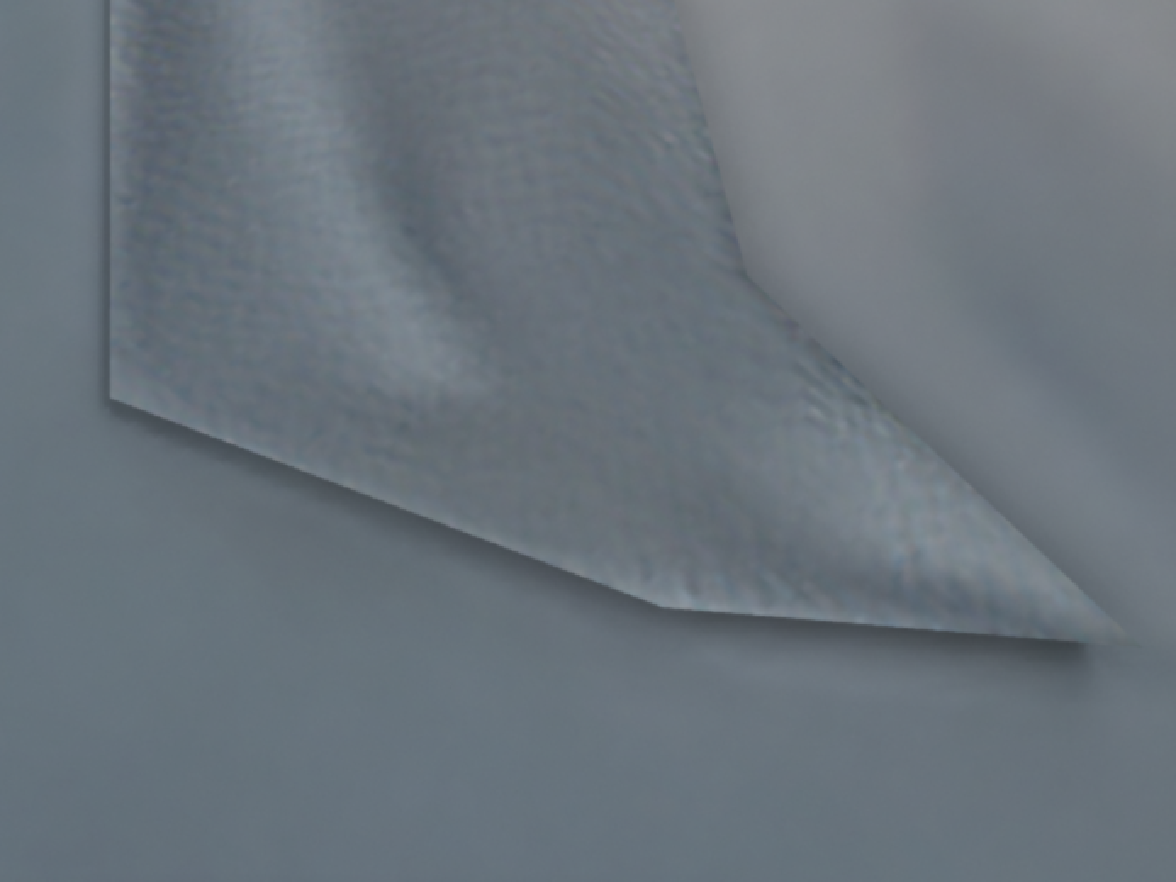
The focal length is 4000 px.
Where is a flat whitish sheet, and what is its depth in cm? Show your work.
Location: (465, 256)
Edge pixels: (118, 400), (683, 37)
Size in the image = sqrt((683 - 118)**2 + (400 - 37)**2) = 672 px
Real size ~ 6.6 cm
Distance = focal length * real size / size in the image = 4000 * 6.6 / 672 = 39.3 cm
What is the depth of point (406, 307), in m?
0.380
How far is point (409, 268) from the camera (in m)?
0.382
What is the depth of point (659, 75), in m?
0.390
